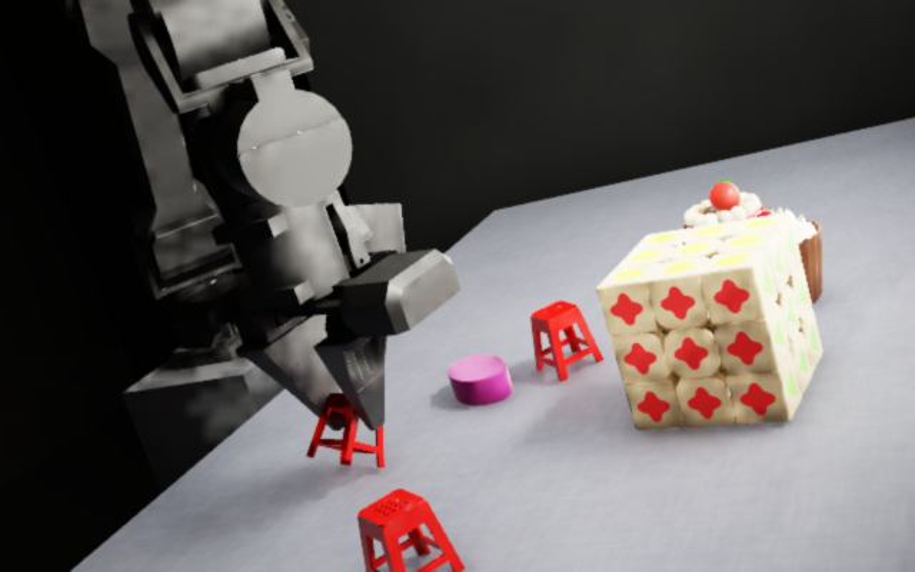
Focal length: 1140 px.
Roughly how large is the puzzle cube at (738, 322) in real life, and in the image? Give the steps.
Real size ≈ 11.6 cm
Edge pixels: (615, 352), (811, 306)
Size in the image = √((811 - 615)² + (352 - 306)²) = 201 px
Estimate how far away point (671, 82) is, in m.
1.22
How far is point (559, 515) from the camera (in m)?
0.57
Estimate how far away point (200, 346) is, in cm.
69.9
